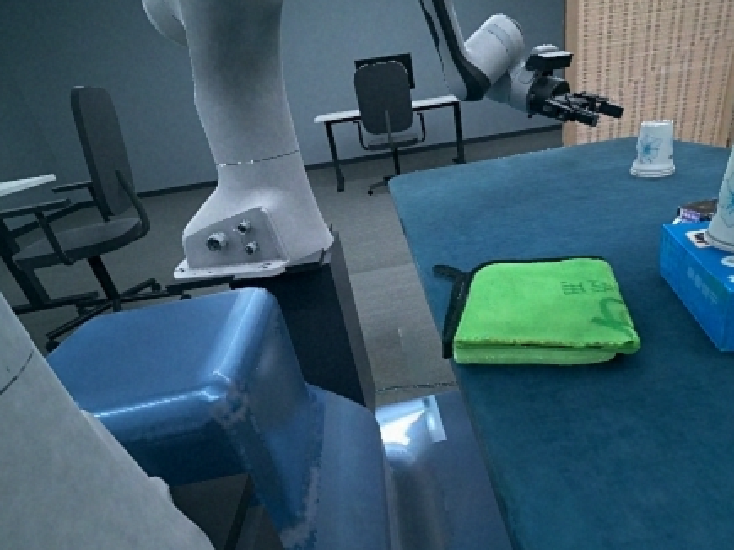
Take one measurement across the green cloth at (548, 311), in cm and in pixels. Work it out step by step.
Physical size: about 14.7 cm
Endpoints: (445, 316), (627, 308)
Apparent size = sqrt((627 - 445)^2 + (316 - 308)^2) = 182 px
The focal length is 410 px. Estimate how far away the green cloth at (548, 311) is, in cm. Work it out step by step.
Distance from the camera = focal length * physical size / apparent size = 410 * 14.7 / 182 = 33.1 cm
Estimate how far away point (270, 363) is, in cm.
38.5
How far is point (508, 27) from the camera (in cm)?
79.0
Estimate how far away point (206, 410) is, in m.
0.29
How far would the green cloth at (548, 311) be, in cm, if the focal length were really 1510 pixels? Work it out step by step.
Distance from the camera = focal length * physical size / apparent size = 1510 * 14.7 / 182 = 122.0 cm
